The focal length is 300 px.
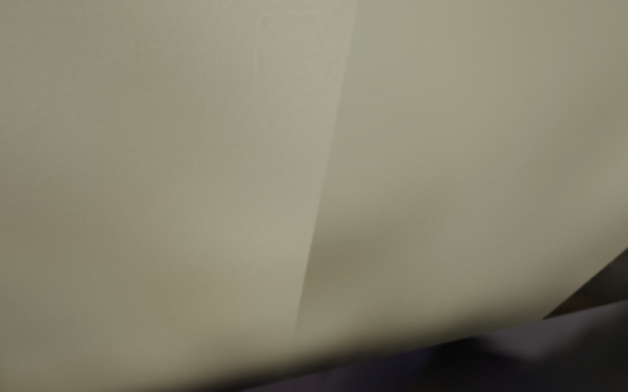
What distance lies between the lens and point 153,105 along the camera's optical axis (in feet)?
0.859

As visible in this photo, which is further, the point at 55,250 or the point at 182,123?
the point at 55,250

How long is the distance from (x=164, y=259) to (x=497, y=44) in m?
0.450

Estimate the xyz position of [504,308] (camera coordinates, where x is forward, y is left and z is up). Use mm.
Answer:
(834, -527, -310)

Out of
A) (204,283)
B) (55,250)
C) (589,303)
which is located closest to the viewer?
(55,250)

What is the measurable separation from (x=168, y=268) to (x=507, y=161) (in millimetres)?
490

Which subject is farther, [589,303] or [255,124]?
[589,303]

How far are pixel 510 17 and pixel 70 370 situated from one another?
2.518ft

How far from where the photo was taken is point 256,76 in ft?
0.880

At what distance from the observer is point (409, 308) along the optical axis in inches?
26.39

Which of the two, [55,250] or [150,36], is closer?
[150,36]

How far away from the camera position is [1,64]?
0.713ft

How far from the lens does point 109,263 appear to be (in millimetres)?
364

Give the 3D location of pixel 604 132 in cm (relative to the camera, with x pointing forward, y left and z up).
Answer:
(44.7, -43.0, 9.4)

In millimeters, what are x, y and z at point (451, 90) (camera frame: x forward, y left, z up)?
(330, -151, 116)

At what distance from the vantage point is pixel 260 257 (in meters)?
0.429

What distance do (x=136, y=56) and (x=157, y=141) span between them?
0.246 feet

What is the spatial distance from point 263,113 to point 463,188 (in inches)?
12.49

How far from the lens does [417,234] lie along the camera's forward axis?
0.493m

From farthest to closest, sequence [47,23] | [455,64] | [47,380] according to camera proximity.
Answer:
[47,380], [455,64], [47,23]

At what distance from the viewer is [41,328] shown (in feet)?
1.335

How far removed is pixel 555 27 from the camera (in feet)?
1.028

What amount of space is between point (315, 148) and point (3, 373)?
571 millimetres
